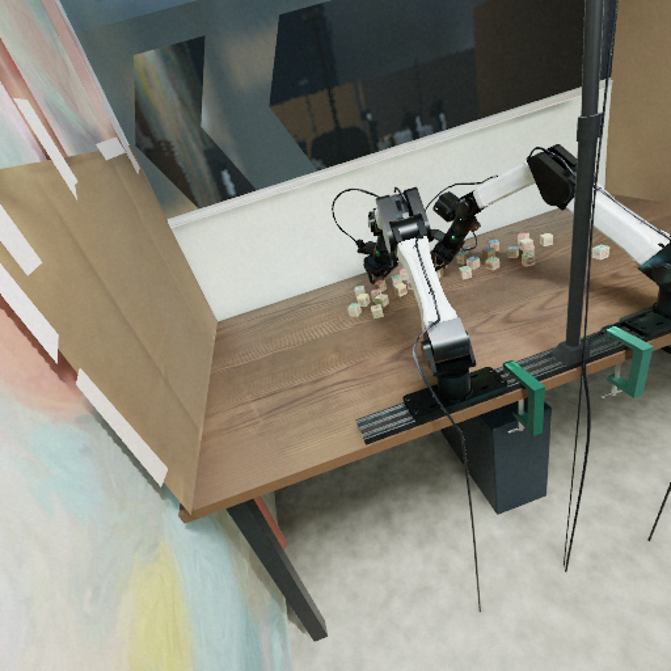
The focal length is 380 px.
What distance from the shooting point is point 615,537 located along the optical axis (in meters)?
1.162

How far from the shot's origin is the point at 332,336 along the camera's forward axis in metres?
1.118

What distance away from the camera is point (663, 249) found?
2.423 ft

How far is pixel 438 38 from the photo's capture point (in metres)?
1.174

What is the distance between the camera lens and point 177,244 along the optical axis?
1.235 metres

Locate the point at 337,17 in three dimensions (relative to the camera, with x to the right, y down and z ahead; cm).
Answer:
(0.6, -91.1, 109.4)

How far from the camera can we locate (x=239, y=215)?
4.105 ft

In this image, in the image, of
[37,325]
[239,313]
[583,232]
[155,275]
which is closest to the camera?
[37,325]

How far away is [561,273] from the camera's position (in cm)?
109.3

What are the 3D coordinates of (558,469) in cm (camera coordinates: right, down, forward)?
(81.3, 48.8, 138.8)

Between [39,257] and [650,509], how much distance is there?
1.693 meters

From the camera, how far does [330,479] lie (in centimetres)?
160.2

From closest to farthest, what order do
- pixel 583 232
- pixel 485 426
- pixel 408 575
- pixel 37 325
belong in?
1. pixel 37 325
2. pixel 583 232
3. pixel 485 426
4. pixel 408 575

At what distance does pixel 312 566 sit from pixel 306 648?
0.229 m

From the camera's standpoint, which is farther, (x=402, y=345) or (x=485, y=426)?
(x=485, y=426)

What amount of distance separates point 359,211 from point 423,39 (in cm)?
53.3

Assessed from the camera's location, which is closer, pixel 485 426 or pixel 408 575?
pixel 485 426

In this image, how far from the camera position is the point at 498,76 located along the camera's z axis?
126.3 cm

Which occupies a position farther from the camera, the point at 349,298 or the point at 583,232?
the point at 349,298

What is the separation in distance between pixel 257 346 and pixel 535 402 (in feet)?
2.531

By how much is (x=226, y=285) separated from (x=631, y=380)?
3.861 feet

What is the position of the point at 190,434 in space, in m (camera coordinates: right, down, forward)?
(-0.315, 0.215, 0.830)

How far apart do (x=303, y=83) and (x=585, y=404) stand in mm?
1614
